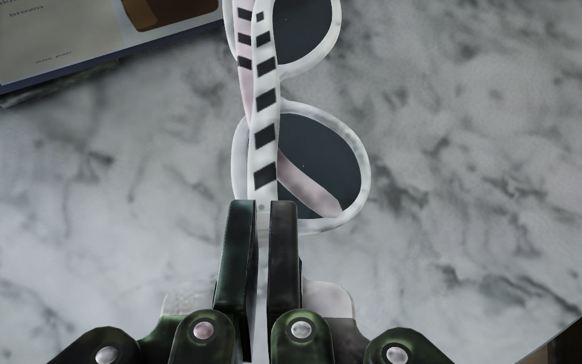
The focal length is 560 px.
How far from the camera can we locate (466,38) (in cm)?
33.2

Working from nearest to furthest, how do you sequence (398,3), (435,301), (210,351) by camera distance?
1. (210,351)
2. (435,301)
3. (398,3)

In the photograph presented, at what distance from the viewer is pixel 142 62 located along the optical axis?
0.324 metres

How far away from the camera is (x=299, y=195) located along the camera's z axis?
16.4 cm

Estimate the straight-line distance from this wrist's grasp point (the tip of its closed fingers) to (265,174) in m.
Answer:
0.015

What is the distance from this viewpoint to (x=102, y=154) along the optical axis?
311 millimetres

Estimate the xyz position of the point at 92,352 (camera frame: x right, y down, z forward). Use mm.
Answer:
(-38, 33, 107)

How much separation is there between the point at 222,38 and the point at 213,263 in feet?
0.429

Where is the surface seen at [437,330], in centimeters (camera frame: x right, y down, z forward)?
(7.6, 7.7, 29.2)

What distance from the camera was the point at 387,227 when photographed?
304 millimetres

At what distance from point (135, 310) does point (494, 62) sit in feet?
0.801

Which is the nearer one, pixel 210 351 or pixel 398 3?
pixel 210 351

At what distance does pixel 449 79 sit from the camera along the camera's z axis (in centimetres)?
32.5

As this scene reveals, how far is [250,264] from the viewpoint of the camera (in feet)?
0.425

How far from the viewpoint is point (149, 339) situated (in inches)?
4.59

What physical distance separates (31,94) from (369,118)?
0.618ft

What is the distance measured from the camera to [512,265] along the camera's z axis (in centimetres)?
30.0

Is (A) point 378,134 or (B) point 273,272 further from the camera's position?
(A) point 378,134

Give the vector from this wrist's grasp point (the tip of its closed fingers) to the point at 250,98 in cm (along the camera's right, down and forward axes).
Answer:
(-0.5, -3.8, 1.8)

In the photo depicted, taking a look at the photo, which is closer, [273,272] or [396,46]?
[273,272]

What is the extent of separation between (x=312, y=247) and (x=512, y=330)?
0.369 feet

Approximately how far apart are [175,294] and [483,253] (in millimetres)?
218

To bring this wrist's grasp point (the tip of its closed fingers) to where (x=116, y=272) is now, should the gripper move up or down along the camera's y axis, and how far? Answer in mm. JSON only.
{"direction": "down", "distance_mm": 35}

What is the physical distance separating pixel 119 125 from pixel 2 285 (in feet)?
0.339

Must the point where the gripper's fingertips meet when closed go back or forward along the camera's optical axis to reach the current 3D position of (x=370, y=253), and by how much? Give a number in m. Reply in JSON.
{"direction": "forward", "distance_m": 0.146}

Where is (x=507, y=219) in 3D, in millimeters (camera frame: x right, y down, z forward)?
(118, 21, 306)

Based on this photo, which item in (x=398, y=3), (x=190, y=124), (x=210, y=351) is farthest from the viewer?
(x=398, y=3)
